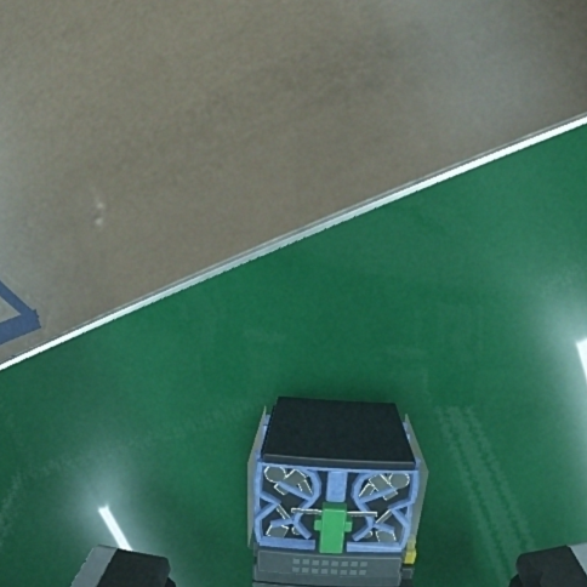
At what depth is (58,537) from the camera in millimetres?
147

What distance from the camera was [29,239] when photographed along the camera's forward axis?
19.4cm

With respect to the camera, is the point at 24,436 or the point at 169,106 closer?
the point at 24,436

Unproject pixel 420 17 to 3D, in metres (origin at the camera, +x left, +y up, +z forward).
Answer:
(-0.048, 0.106, 0.155)

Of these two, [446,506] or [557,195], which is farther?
[446,506]

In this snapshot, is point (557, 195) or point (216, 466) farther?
point (216, 466)

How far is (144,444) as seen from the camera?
0.129 m

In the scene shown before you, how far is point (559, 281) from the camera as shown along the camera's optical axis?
10.6 cm

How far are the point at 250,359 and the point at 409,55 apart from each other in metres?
0.127

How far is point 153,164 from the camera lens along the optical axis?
18.0 centimetres

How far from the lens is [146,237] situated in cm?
18.7

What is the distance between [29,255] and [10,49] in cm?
9.8

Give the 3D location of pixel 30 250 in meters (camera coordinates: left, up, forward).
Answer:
(0.122, 0.017, 0.195)

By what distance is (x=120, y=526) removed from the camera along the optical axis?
14.0 cm

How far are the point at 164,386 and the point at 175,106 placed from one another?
11.2 centimetres

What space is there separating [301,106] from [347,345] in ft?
0.327

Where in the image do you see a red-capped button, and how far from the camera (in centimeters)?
(349, 550), 9.2 centimeters

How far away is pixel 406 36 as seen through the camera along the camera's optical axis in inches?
6.21
